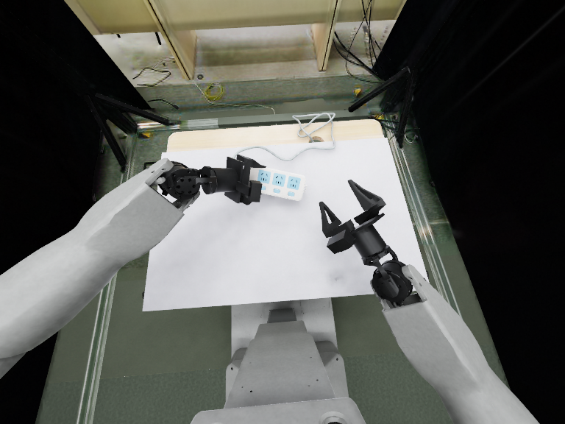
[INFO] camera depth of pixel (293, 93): 153.1 centimetres
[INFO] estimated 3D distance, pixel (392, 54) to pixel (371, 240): 169.2 centimetres
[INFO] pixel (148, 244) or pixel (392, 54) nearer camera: pixel (148, 244)
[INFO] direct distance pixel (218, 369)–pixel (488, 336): 160.7 centimetres
